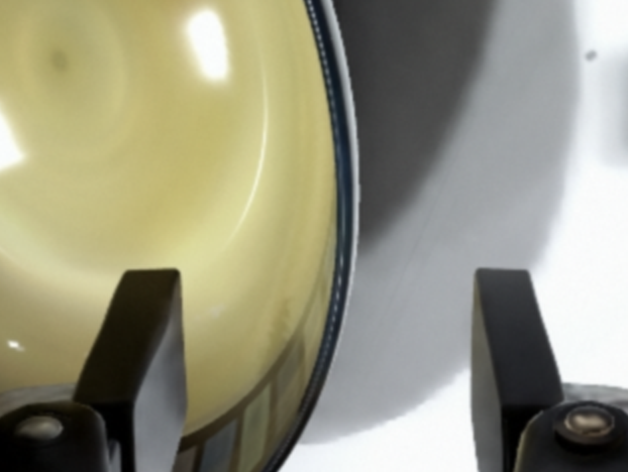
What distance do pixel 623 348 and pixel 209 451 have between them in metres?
0.084

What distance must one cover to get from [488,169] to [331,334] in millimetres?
63

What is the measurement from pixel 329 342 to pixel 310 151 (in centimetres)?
5.1

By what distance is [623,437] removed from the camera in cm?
12.8

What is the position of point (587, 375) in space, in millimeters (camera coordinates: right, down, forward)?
(55, 28, 269)

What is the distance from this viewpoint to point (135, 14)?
0.277m

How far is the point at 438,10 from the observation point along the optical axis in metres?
0.258

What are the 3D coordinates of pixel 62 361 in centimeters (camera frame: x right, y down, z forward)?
(-5.8, 2.9, 31.6)

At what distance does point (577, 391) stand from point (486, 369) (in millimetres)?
12

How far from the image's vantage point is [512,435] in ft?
0.456

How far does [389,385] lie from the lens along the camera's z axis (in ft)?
0.974

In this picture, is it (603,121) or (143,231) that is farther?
(143,231)

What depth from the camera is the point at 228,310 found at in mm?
286

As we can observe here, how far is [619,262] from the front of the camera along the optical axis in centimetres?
25.6

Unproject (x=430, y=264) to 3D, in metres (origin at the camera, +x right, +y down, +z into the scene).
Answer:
(0.024, 0.006, 0.280)

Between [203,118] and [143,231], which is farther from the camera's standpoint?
[143,231]

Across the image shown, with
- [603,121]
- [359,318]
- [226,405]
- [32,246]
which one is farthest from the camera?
[32,246]

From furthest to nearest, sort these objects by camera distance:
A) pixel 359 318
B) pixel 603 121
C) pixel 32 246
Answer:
pixel 32 246, pixel 359 318, pixel 603 121

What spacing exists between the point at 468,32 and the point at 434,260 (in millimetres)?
50

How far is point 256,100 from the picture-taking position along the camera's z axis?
268mm

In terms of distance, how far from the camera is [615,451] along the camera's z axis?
0.418 feet

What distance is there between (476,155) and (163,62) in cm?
6.8

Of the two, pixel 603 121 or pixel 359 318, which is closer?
pixel 603 121
